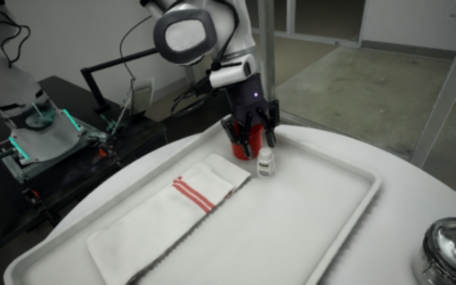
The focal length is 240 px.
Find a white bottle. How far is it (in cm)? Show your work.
Pixel: (264, 159)
Edge pixels: (266, 147), (266, 179)
Span in pixels = 179 - 147 = 32 px
Physical span: about 7.9 cm
Distance from the camera = focal length * physical span / span in pixels = 240 * 7.9 / 32 = 59.2 cm
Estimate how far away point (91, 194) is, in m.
0.631
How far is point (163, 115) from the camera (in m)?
2.344
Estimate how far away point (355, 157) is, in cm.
60.3
